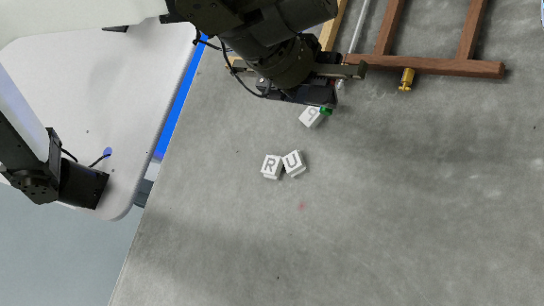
1. closest to cam between the rod at (354, 43) and the point at (19, 48)?
the rod at (354, 43)
2. checking depth order, the point at (94, 284) or the point at (161, 258) nearer the camera?
the point at (161, 258)
3. Give me the range from the camera to the point at (245, 42).
53 centimetres
4. Could you estimate how far the point at (275, 192) is from the camera?
70 centimetres
5. Give the depth of the point at (333, 103) relative to the camera.
67 centimetres
6. What is the true 3D distance from the point at (333, 103) to the rod at (354, 43)?
9 centimetres
7. Would the point at (345, 248) be more than 40 centimetres from the camera in this shot?
yes
